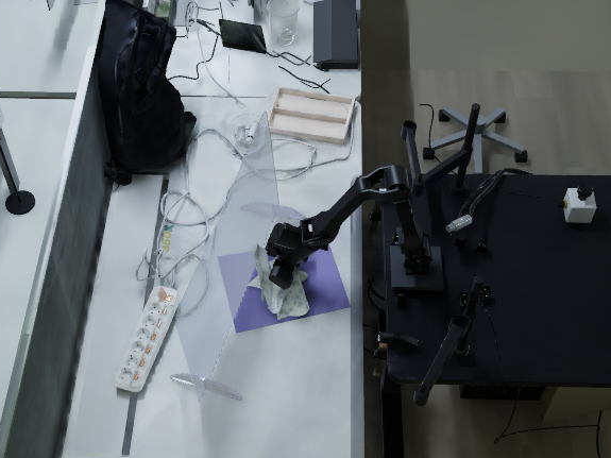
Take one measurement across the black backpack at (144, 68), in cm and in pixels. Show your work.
True size ≈ 47.6 cm
Edges: (140, 8), (151, 169)
Size in the image = sqrt((151 - 140)^2 + (169 - 8)^2) = 161 px
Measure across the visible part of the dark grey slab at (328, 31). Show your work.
True size ≈ 14.6 cm
Edges: (313, 31), (356, 31)
Size in the image = 356 - 313 = 43 px
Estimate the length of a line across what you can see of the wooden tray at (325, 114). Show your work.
True size ≈ 28.2 cm
Edges: (263, 108), (350, 121)
Size in the image = sqrt((350 - 263)^2 + (121 - 108)^2) = 88 px
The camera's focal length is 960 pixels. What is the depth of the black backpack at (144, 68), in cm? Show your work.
Distance from the camera = focal length * true size / size in the image = 960 * 47.6 / 161 = 283.8 cm
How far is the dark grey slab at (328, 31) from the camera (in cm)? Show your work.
Distance from the camera = focal length * true size / size in the image = 960 * 14.6 / 43 = 326.0 cm
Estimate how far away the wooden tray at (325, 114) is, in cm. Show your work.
Distance from the camera = focal length * true size / size in the image = 960 * 28.2 / 88 = 307.6 cm
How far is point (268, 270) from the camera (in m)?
2.69
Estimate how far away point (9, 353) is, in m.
2.59
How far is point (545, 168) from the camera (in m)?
3.86
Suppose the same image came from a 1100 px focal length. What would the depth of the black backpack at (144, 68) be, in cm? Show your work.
Distance from the camera = focal length * true size / size in the image = 1100 * 47.6 / 161 = 325.2 cm
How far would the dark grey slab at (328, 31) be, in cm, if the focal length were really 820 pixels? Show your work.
Distance from the camera = focal length * true size / size in the image = 820 * 14.6 / 43 = 278.4 cm
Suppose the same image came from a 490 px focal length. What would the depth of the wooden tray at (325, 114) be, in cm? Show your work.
Distance from the camera = focal length * true size / size in the image = 490 * 28.2 / 88 = 157.0 cm
